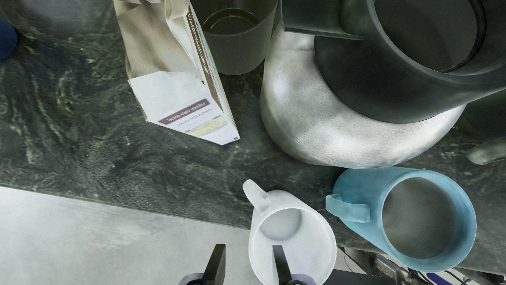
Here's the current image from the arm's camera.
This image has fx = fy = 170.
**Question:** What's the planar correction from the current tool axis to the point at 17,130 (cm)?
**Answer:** The alignment correction needed for the point at 17,130 in the tool frame is 32.1 centimeters to the left and 10.9 centimeters up.

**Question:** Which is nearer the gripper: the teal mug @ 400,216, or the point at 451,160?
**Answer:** Nearer: the teal mug @ 400,216

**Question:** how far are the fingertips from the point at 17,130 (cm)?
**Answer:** Estimated at 35.4 centimeters.

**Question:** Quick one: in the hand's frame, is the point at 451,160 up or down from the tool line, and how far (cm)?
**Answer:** The up/down move of the end effector in its own frame that lines it up with the point at 451,160 is 6.9 centimeters up.

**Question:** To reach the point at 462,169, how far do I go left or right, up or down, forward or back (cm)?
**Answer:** 28.6 centimeters to the right, 5.5 centimeters up and 10.4 centimeters forward in the hand's frame.

